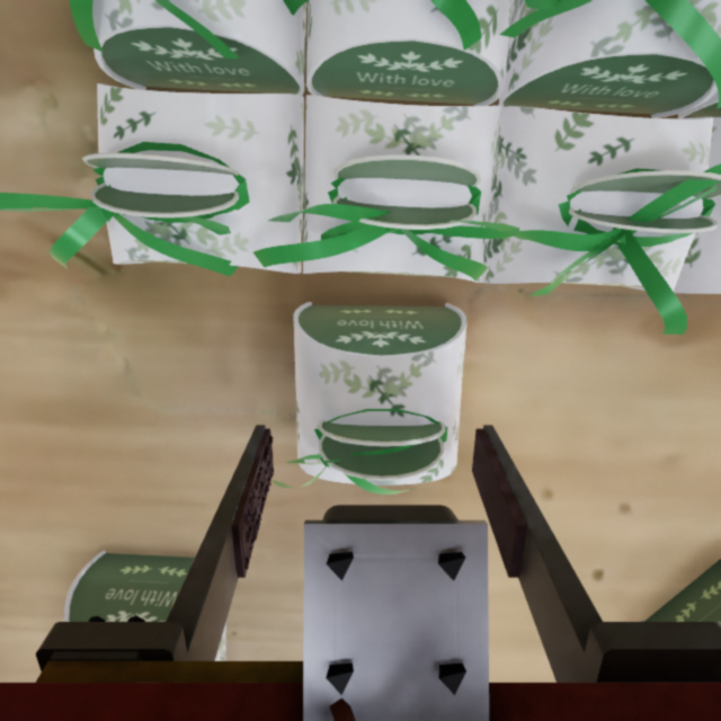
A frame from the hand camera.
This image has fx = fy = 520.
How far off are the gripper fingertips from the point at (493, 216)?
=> Roughly 0.102m
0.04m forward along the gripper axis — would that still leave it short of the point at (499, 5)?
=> No
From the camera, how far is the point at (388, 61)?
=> Roughly 0.173m
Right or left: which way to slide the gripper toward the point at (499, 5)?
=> Right
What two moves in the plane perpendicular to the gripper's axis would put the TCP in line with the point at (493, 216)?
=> 0.047m to the right / 0.081m up
